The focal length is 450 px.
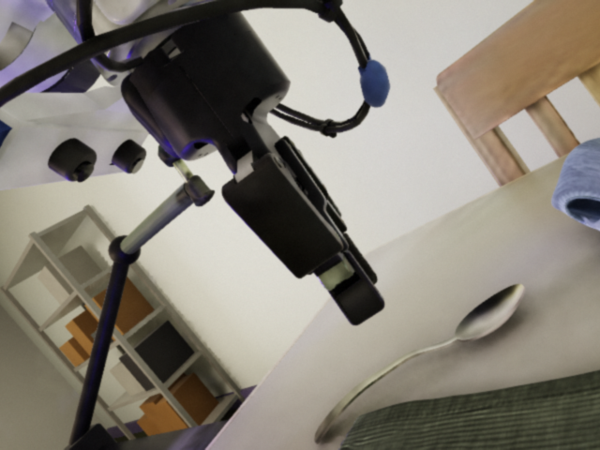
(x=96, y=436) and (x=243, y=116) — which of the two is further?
(x=96, y=436)

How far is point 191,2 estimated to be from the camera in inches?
8.73

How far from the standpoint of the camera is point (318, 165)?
1.642 m

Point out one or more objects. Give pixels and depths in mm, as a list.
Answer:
- silver utensil (473, 322): 272 mm

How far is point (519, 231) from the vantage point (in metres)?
0.353

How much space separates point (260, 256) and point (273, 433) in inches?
67.86

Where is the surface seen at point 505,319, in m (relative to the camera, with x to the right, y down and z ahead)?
(0.114, 0.052, 0.245)

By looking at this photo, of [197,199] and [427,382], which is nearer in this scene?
[427,382]

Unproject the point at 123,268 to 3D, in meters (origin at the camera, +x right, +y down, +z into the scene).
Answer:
(-0.319, 0.079, 0.828)

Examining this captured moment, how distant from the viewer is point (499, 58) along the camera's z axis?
0.527 meters

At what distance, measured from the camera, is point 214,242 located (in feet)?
7.152

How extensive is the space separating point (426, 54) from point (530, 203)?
3.286 ft

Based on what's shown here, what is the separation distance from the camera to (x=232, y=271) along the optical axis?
221.5 centimetres

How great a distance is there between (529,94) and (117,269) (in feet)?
2.331

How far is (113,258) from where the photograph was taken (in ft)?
2.689

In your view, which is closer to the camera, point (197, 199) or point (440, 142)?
point (197, 199)

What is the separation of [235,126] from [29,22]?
5.54 inches

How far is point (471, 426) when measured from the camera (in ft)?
0.654
